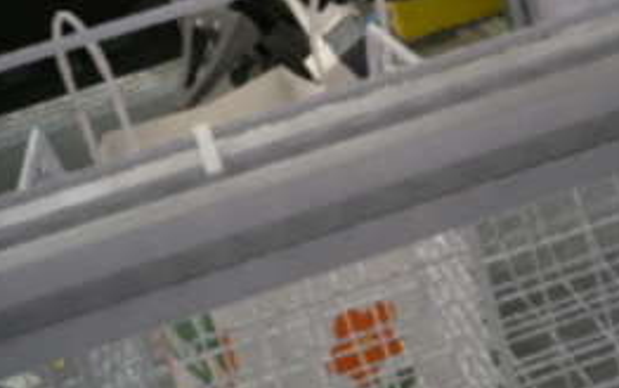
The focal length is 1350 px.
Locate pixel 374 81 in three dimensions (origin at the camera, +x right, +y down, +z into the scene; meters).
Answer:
(0.017, -0.030, 0.358)

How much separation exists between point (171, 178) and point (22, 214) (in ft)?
0.12

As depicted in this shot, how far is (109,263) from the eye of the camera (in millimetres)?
326

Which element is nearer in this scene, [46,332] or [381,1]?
[46,332]

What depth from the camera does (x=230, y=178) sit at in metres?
0.33

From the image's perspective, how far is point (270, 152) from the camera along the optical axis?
34.3cm

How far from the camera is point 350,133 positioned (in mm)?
349

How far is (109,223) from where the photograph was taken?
32.8 cm

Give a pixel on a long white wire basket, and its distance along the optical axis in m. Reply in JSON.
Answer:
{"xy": [471, 244], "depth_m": 0.372}

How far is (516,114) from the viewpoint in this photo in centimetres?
33.1

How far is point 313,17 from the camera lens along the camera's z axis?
0.69 m

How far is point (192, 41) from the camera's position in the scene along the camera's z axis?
960mm

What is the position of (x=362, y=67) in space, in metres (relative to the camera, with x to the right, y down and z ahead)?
(0.035, -0.084, 0.899)

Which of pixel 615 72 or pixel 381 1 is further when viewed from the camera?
pixel 381 1

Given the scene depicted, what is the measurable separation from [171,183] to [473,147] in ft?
0.25

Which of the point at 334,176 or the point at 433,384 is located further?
the point at 433,384

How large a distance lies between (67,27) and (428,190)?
2360mm
